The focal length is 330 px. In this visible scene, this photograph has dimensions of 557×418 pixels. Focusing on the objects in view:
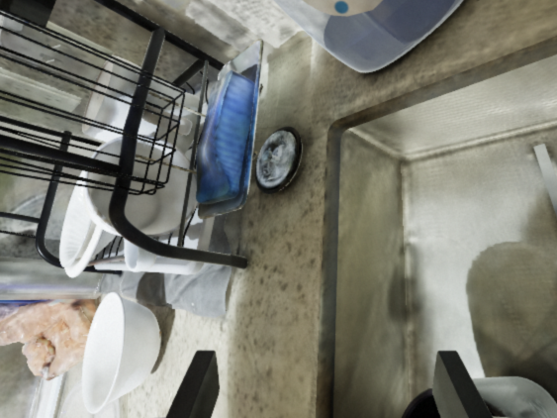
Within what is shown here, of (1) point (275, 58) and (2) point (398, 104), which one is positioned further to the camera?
(1) point (275, 58)

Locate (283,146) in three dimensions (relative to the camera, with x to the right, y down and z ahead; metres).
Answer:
(0.008, -0.074, 0.383)

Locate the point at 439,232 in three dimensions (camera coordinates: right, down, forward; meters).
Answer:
(0.194, 0.027, 0.380)

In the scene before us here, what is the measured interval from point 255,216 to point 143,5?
274 mm

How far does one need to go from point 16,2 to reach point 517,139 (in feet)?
1.529

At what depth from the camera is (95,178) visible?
398mm

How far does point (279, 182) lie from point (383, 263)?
0.500 feet

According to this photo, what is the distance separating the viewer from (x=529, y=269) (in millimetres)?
305

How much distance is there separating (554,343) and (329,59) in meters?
0.356

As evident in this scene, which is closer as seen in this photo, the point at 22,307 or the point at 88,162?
the point at 88,162

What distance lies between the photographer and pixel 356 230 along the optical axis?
0.353 metres

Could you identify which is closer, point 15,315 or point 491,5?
point 491,5

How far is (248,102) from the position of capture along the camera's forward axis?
12.97 inches

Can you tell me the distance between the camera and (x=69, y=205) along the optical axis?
2.140 ft

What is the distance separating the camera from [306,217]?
338mm

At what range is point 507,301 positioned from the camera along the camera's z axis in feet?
1.036

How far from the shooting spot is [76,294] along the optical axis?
2.441ft
